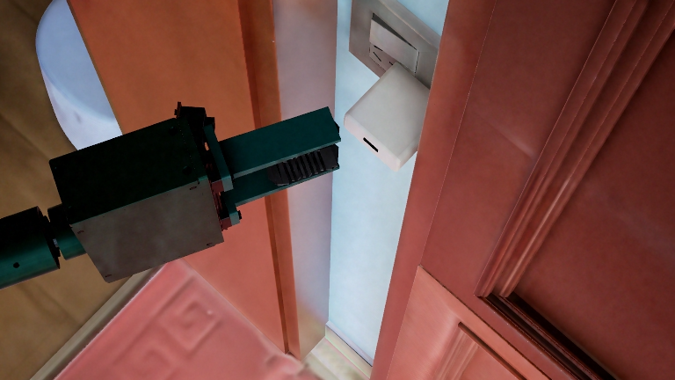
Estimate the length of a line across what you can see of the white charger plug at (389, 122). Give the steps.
Actual size ≈ 5.7 cm
Edges: (366, 147), (425, 85)
Size in pixels = √((425 - 366)² + (147 - 85)²) = 86 px
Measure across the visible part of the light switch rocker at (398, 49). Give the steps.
Actual size ≈ 4.0 cm
Edges: (370, 26), (417, 65)
Size in pixels = √((417 - 370)² + (65 - 26)²) = 61 px
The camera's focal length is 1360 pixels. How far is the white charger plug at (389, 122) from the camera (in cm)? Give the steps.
Depth = focal length · actual size / size in pixels = 1360 · 5.7 / 86 = 90.1 cm
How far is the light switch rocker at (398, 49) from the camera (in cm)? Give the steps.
Depth = focal length · actual size / size in pixels = 1360 · 4.0 / 61 = 89.2 cm
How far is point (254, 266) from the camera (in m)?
1.63
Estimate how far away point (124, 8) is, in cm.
109.5
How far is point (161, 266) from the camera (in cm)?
210.6
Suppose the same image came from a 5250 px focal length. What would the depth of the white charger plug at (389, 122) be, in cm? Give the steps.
Depth = focal length · actual size / size in pixels = 5250 · 5.7 / 86 = 348.0 cm
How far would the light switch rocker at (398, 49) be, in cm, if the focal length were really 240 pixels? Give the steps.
Depth = focal length · actual size / size in pixels = 240 · 4.0 / 61 = 15.7 cm
